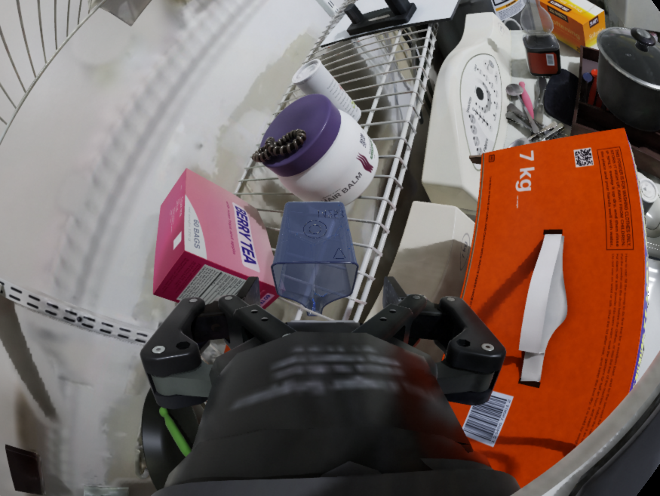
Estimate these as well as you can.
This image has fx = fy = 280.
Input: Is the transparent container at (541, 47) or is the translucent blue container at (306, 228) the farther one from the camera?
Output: The transparent container
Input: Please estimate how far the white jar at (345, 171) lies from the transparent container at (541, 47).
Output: 63.9 cm
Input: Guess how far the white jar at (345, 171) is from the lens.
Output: 25.2 cm
